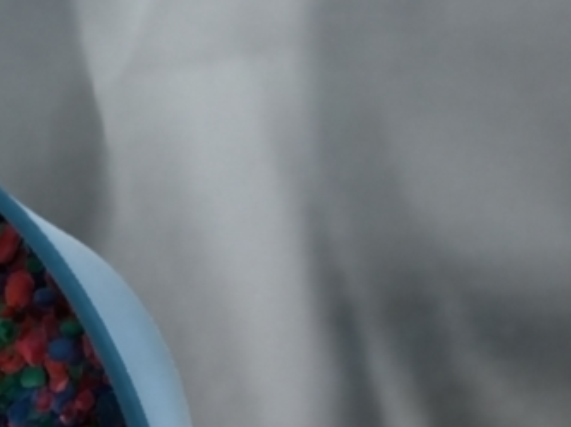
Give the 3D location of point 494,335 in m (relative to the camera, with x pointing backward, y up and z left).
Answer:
(-0.207, -0.038, -0.065)

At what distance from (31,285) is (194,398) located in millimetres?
124

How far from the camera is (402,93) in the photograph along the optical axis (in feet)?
0.693

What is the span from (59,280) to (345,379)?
14.6 centimetres

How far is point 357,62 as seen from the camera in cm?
21.4

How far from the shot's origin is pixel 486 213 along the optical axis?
0.207m

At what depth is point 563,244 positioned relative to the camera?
0.202m

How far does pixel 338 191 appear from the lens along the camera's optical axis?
0.217 metres

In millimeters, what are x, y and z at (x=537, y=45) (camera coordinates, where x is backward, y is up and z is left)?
(-201, 55, -79)

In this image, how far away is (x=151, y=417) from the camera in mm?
98

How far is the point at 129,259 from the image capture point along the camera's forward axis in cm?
23.8

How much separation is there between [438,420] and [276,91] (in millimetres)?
125

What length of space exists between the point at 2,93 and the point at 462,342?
0.698ft

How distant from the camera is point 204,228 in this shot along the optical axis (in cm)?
23.0

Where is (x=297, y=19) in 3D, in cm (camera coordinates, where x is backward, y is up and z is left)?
(-21.9, 7.3, -0.4)

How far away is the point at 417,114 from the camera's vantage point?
0.690 ft

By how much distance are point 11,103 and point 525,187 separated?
0.686 ft
